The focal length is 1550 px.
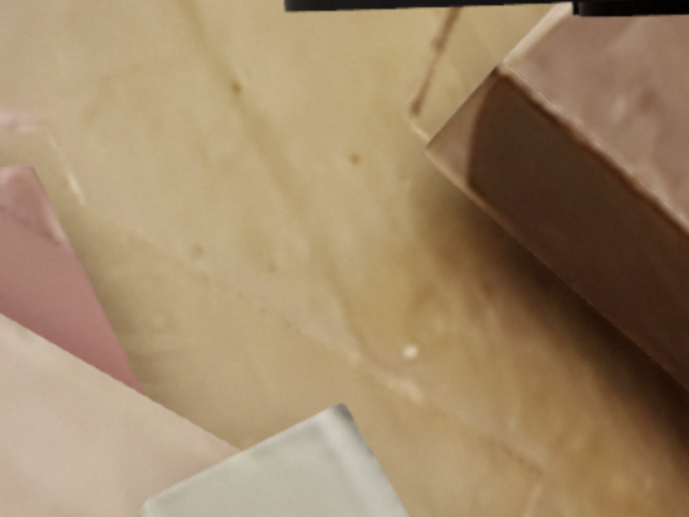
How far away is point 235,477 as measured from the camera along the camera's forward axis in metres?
0.15

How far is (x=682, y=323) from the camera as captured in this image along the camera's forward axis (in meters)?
0.25

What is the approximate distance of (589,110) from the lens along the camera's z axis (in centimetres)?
23.8

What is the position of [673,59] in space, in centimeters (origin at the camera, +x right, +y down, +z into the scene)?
(5.4, -3.3, 25.3)

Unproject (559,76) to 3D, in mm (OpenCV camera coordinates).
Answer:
(33, -28, 239)

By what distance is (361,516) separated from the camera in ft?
0.50

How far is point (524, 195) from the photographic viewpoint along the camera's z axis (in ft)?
0.82

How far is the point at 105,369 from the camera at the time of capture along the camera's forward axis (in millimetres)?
211

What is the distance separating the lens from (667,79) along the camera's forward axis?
24.9 centimetres

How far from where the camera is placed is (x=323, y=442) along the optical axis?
6.14 inches

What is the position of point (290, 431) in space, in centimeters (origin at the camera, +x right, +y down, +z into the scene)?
(-0.5, 1.7, 15.5)

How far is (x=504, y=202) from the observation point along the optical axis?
0.830ft
